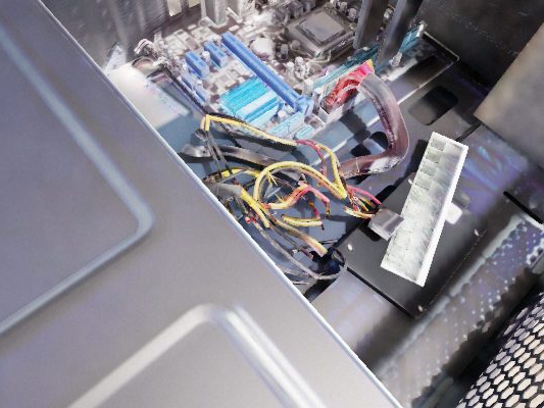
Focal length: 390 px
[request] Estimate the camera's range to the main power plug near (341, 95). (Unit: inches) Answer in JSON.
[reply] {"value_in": 12.1}
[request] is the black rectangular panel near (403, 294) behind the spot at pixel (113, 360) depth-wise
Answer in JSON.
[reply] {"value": true}
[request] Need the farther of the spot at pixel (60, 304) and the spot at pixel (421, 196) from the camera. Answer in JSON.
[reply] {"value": "spot at pixel (421, 196)"}
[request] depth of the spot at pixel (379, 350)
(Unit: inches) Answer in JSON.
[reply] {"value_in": 9.9}
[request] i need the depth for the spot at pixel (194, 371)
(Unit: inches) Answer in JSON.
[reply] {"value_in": 3.8}
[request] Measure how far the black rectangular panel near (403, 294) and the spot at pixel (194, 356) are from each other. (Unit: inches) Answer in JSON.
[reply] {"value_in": 7.8}
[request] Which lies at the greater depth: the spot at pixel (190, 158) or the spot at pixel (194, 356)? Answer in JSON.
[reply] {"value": "spot at pixel (190, 158)"}
